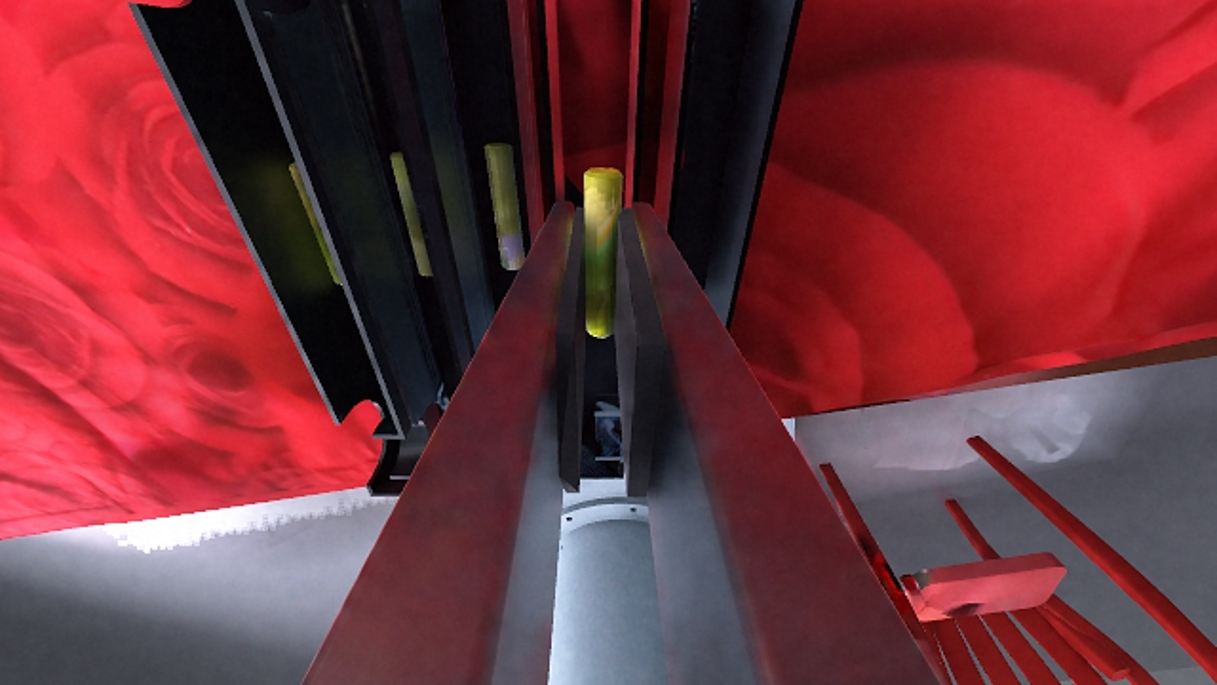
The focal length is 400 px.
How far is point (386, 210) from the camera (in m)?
0.122
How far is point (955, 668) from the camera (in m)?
0.826
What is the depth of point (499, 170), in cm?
11.4
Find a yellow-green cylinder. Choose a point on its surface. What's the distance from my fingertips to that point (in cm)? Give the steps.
Where the fingertips would meet: at (601, 267), depth ≈ 9.3 cm
Yellow-green cylinder: at (508, 202), depth ≈ 11.9 cm
Ahead = object depth - fingertip depth = 11.9 - 9.3 = 2.6 cm
Right of the fingertips ≈ -2.8 cm
Down from the fingertips ≈ -2.4 cm
Total distance = √(ahead² + right² + down²) = √(2.6² + (-2.8)² + (-2.4)²) = 4.5 cm
